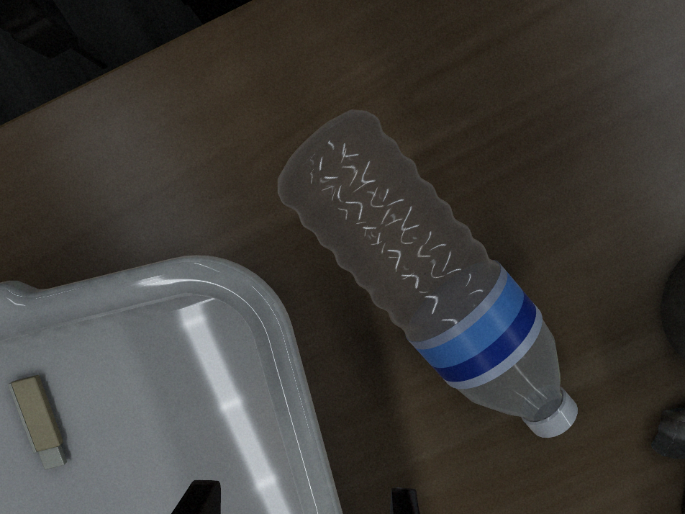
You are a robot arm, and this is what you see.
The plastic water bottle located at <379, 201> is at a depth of 197 mm.
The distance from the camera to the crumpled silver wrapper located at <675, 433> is 267 mm.
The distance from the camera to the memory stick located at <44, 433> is 261 mm.
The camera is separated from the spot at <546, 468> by 282 mm.
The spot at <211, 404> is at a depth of 268 mm.
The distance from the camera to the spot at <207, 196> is 256 mm.
